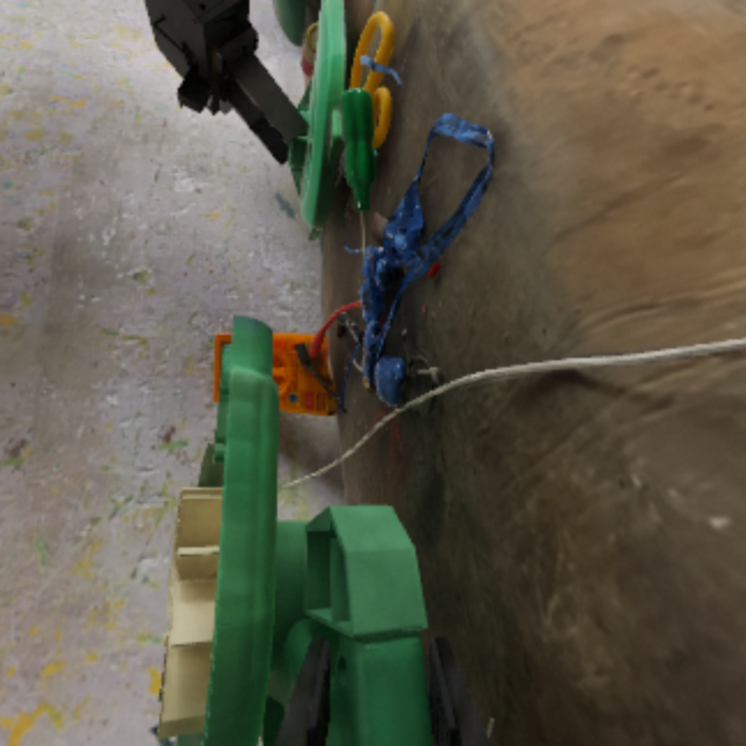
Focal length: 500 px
Operator: Up or down, going by the wrist camera, to point the end effector at the yellow handled scissors seen at (389, 35)?
Options: up | down
Robot: up
Operator: To aim straight at the green blower cover seen at (312, 146), how far up or down in the gripper frame should the gripper travel?
Options: up 29 centimetres | down 29 centimetres
Robot: up 29 centimetres
Operator: L/R offset to the green blower cover seen at (312, 146) from the tips?
Options: left 5 centimetres | right 5 centimetres
Robot: left 5 centimetres
Operator: What tool-frame translation puts the tip on the green handled screwdriver seen at (356, 116)?
Options: left 1 centimetre, down 27 centimetres and forward 13 centimetres | left 1 centimetre, up 27 centimetres and forward 13 centimetres
Robot: left 1 centimetre, up 27 centimetres and forward 13 centimetres
Operator: Robot, how far forward along the gripper's axis is the crumpled blue tape seen at (370, 292) from your fingertips?
Options: 13 centimetres | 5 centimetres | 8 centimetres
Robot: 13 centimetres
Operator: Relative to the claw's center line in the wrist camera, how far up or down is the crumpled blue tape seen at (370, 292)?
Options: up 15 centimetres | down 15 centimetres
Robot: up 15 centimetres
